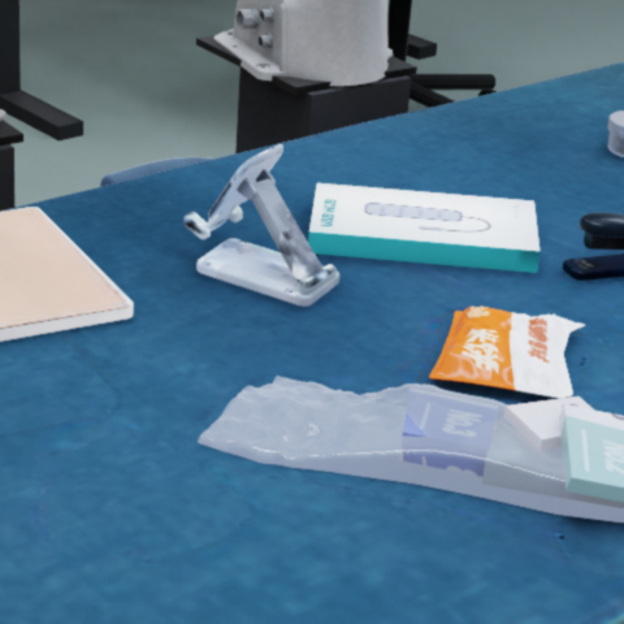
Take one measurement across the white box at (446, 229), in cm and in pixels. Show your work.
Real size ≈ 19.3 cm
Edges: (310, 218), (537, 237)
Size in pixels = sqrt((537 - 310)^2 + (237 - 218)^2) = 228 px
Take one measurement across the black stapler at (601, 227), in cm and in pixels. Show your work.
Real size ≈ 3.1 cm
Edges: (601, 212), (601, 249)
Size in pixels = 249 - 212 = 37 px
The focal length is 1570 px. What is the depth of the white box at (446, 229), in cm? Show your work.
Distance = focal length * real size / size in pixels = 1570 * 19.3 / 228 = 132.9 cm
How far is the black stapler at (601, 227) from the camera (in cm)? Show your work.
Distance = focal length * real size / size in pixels = 1570 * 3.1 / 37 = 131.5 cm
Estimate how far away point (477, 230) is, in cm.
133.6
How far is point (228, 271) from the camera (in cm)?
126.8
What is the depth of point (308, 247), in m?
1.255
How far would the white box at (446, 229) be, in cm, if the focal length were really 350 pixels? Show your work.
Distance = focal length * real size / size in pixels = 350 * 19.3 / 228 = 29.6 cm
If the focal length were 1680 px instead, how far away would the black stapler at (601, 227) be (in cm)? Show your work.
Distance = focal length * real size / size in pixels = 1680 * 3.1 / 37 = 140.8 cm
